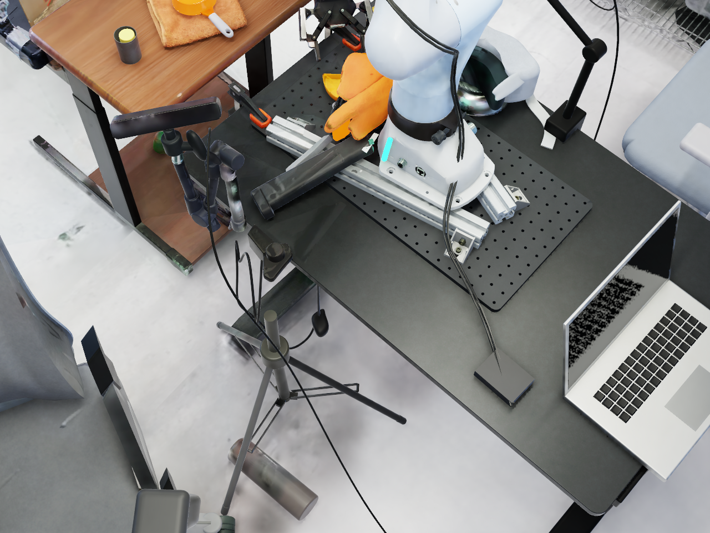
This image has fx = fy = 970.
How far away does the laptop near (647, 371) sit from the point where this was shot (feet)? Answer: The depth is 5.4 feet.
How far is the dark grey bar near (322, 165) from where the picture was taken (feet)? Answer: I'd estimate 5.8 feet.
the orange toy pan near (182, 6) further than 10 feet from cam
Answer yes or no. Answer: No
